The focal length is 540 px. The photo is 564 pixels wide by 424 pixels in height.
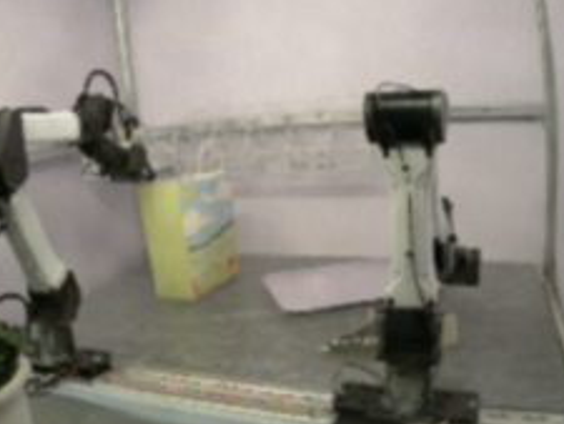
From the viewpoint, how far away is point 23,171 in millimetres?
767

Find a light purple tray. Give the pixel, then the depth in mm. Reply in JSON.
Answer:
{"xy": [349, 287], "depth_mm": 1227}

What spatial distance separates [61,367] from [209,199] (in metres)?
0.54

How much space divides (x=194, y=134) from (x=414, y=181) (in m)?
1.04

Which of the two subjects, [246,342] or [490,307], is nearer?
[246,342]

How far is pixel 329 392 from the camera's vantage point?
2.581ft

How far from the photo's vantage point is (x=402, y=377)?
2.154ft

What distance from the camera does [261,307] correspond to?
3.763 ft

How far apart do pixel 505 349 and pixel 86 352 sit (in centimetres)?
73.9

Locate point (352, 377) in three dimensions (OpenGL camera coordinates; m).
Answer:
(0.114, -0.255, -0.818)

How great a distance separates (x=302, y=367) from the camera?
86.3 cm

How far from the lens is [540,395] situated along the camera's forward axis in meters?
0.71

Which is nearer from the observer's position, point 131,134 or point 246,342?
point 246,342

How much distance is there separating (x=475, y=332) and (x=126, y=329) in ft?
2.27

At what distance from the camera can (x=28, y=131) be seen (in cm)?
80.5

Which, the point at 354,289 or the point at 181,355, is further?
the point at 354,289

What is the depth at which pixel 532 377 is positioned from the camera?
2.504 feet

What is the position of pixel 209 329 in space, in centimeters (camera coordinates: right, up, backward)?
(-14.2, -23.2, -104.4)
